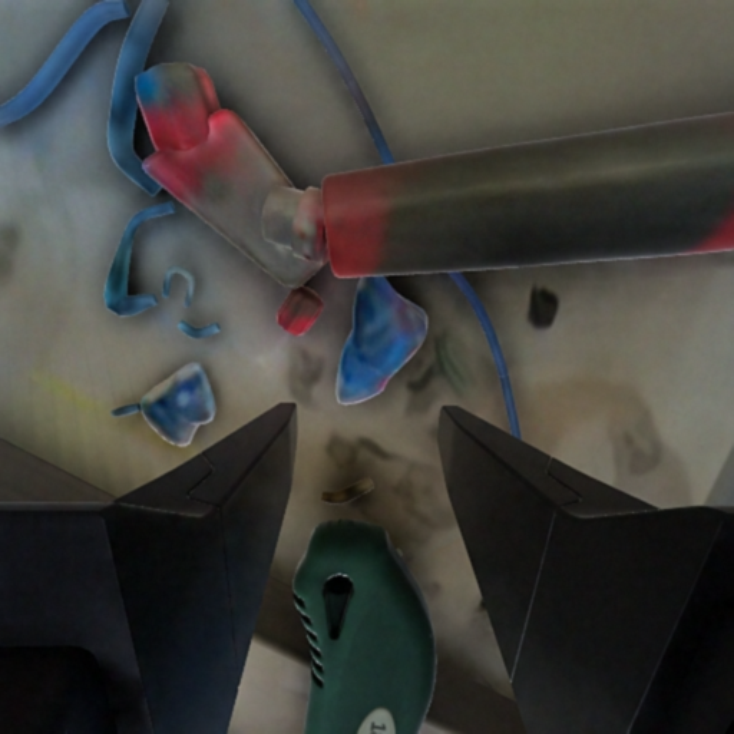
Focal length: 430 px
Measured from the camera, the blue scrap located at 366,373 is 129 mm away.
From the lens, the long blue wire located at 327,39 is about 113 mm away.
Looking through the camera, the bent teal-blue strip located at 113,286 is about 125 mm away.
Looking through the camera, the spot at 298,545 is about 158 mm away.
Of the spot at 244,503 and the green utility knife located at 370,691, the lower depth value goes to the spot at 244,503.
From where the picture was taken, the spot at 496,205 is about 98 mm away.
In camera coordinates, the spot at 390,89 has a depth of 119 mm.
